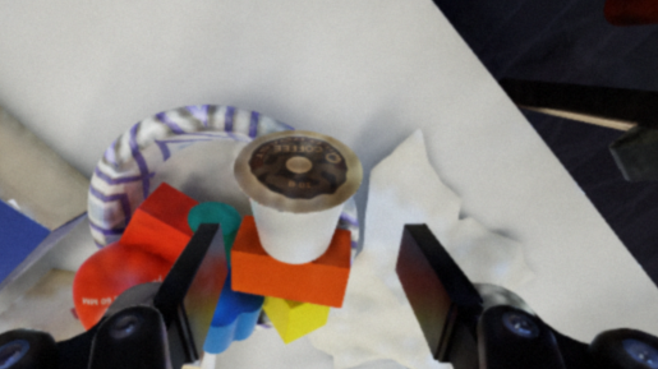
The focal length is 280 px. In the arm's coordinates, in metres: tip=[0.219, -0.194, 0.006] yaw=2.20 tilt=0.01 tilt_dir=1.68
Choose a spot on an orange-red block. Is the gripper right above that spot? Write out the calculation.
Orange-red block: at (254, 263)
Spot straight below the gripper: (310, 230)
Gap right in the picture ~ -0.025 m
Gap up in the picture ~ -0.030 m
Picture right, in the arm's axes = (cos(yaw), sin(yaw)) = (cos(2.20), sin(2.20)) = (-0.589, 0.808)
Picture up, in the arm's axes = (-sin(yaw), cos(yaw)) = (-0.808, -0.589)
Move = gap right * picture right + gap up * picture up = -0.025 * (-0.589, 0.808) + (-0.030) * (-0.808, -0.589) = (0.039, -0.003) m
Target = tip + move = (0.219, -0.194) + (0.039, -0.003) = (0.258, -0.197) m
Length of the move = sqrt(0.039**2 + (-0.003)**2) = 0.039 m
Lined up (within 0.02 m)? 0.039 >= 0.02, so no
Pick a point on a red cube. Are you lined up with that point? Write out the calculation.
Red cube: at (164, 218)
Spot straight below the gripper: (310, 230)
Gap right in the picture ~ -0.072 m
Gap up in the picture ~ -0.012 m, ignoring height (the point only appears above the landing spot because of the viewpoint)
Picture right, in the arm's axes = (cos(yaw), sin(yaw)) = (cos(2.20), sin(2.20)) = (-0.589, 0.808)
Picture up, in the arm's axes = (-sin(yaw), cos(yaw)) = (-0.808, -0.589)
Move = gap right * picture right + gap up * picture up = -0.072 * (-0.589, 0.808) + (-0.012) * (-0.808, -0.589) = (0.052, -0.051) m
Target = tip + move = (0.219, -0.194) + (0.052, -0.051) = (0.271, -0.245) m
Length of the move = sqrt(0.052**2 + (-0.051)**2) = 0.073 m
Lined up (within 0.02 m)? 0.073 >= 0.02, so no
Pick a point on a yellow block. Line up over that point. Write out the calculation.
Yellow block: at (304, 317)
Spot straight below the gripper: (310, 230)
Gap right in the picture ~ -0.001 m
Gap up in the picture ~ -0.066 m
Picture right, in the arm's axes = (cos(yaw), sin(yaw)) = (cos(2.20), sin(2.20)) = (-0.589, 0.808)
Picture up, in the arm's axes = (-sin(yaw), cos(yaw)) = (-0.808, -0.589)
Move = gap right * picture right + gap up * picture up = -0.001 * (-0.589, 0.808) + (-0.066) * (-0.808, -0.589) = (0.054, 0.038) m
Target = tip + move = (0.219, -0.194) + (0.054, 0.038) = (0.273, -0.156) m
Length of the move = sqrt(0.054**2 + 0.038**2) = 0.066 m
Lined up to begin with (within 0.02 m)? 0.066 >= 0.02, so no
